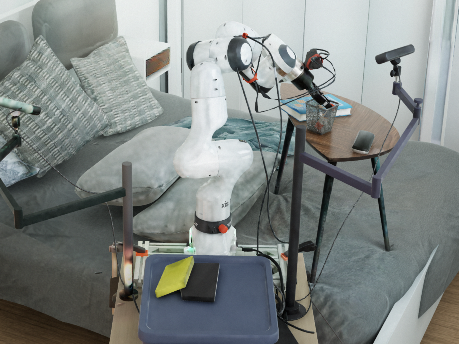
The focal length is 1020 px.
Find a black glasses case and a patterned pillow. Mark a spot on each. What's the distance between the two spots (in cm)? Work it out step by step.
Black glasses case: at (362, 147), depth ≈ 358.3 cm
Patterned pillow: at (126, 111), depth ≈ 491.5 cm
Difference in the image plane ≈ 98.5 cm
Depth difference = 491.5 − 358.3 = 133.2 cm
Straight-line distance = √(difference in the image plane² + depth difference²) = √(98.5² + 133.2²) = 165.7 cm
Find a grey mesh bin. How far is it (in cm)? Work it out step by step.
Position in the image: (324, 130)
Opposite edges: (306, 111), (334, 120)
Span in pixels = √((334 − 306)² + (120 − 111)²) = 29 px
Actual span ≈ 10.7 cm
Distance from the camera = focal length × actual span ÷ span in pixels = 1020 × 10.7 ÷ 29 = 376.3 cm
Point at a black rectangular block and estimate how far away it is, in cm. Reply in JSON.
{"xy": [201, 292], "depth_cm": 286.7}
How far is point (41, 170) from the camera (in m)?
4.341
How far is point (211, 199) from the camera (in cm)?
318.9
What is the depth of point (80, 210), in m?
4.181
